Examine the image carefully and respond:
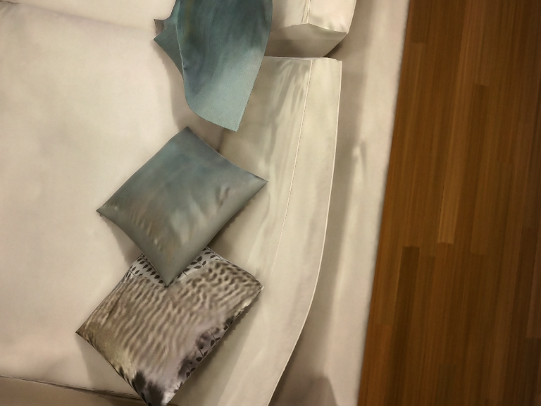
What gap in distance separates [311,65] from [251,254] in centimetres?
49.9

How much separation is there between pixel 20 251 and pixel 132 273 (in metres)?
0.30

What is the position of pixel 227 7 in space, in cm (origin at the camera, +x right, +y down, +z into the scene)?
(-10.9, -49.9, 354.6)

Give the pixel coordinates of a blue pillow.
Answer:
[235, 41]

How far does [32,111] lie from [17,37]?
19.7 centimetres

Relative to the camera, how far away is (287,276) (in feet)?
11.33

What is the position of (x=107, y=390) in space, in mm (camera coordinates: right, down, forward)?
(-433, 498, 3690)

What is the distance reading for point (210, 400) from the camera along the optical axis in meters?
3.50

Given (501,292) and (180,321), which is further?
(501,292)

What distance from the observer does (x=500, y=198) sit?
14.708ft

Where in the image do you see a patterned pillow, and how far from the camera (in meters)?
[203,308], 3.440 meters

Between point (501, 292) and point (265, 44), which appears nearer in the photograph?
point (265, 44)

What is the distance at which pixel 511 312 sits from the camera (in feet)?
14.71

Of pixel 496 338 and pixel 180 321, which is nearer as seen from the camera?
pixel 180 321

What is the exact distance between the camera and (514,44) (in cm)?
450.8

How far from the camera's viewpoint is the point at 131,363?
3.47 m

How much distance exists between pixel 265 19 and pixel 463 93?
1.17m

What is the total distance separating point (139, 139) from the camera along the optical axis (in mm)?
3711

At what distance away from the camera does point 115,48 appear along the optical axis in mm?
3700
